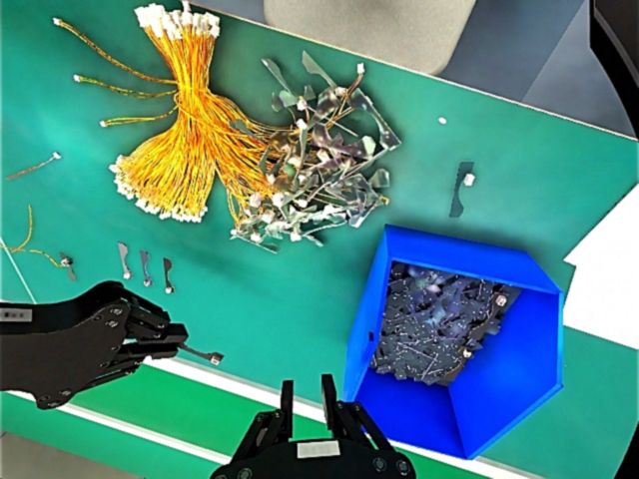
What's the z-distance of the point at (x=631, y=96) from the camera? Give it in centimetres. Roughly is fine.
approximately 1 centimetre
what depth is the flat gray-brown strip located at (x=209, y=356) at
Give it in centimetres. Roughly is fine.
approximately 24 centimetres
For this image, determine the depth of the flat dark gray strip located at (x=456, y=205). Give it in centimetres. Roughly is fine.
approximately 21 centimetres
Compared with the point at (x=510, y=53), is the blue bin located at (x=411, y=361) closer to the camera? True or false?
true
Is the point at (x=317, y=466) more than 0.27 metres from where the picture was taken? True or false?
false
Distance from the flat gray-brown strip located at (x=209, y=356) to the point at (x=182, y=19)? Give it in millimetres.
approximately 258 millimetres
